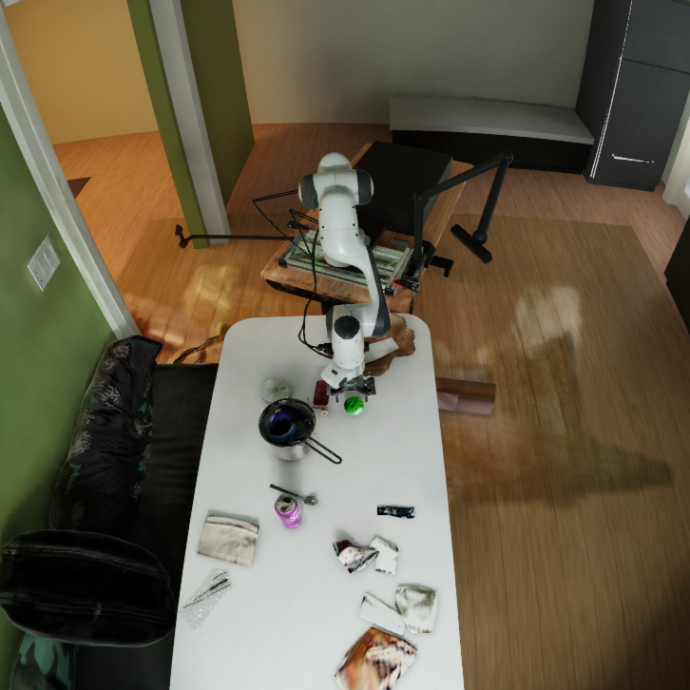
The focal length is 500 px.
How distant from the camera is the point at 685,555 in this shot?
5.930 ft

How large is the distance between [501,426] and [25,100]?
7.962 ft

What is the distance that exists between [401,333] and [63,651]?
5.104ft

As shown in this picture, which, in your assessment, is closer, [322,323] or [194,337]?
[322,323]

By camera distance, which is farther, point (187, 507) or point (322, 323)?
point (322, 323)

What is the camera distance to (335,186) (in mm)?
1377

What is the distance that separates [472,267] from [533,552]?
1838 millimetres

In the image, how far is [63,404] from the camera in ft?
5.358

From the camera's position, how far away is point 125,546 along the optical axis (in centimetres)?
132.2

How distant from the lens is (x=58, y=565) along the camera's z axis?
1.148 meters

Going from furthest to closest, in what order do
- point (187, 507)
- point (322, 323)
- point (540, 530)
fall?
point (540, 530) → point (322, 323) → point (187, 507)

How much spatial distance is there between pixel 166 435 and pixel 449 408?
134.4 cm

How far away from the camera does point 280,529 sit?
4.435ft

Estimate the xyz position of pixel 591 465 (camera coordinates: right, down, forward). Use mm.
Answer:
(1193, 577, 2174)

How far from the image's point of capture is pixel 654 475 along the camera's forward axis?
82.49 inches

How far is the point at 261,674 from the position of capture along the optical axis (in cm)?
108.2

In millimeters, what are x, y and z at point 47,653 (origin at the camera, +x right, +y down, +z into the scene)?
(-890, 899, 1099)
